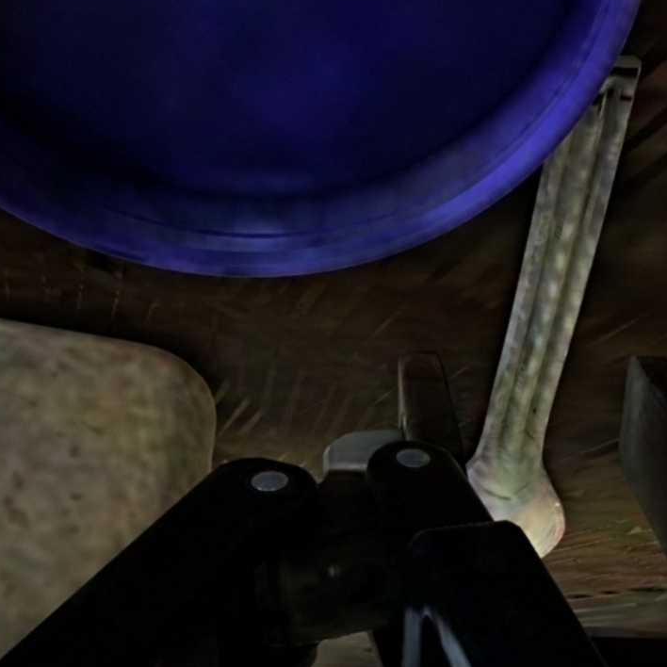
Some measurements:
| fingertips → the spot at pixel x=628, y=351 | 2.8cm. |
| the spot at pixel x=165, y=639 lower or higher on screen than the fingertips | Lower. |
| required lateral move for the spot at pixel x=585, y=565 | Right. |
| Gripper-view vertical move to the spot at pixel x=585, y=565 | Down. |
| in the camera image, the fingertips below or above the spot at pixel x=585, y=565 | Above. |
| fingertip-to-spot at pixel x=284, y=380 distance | 5.0cm. |
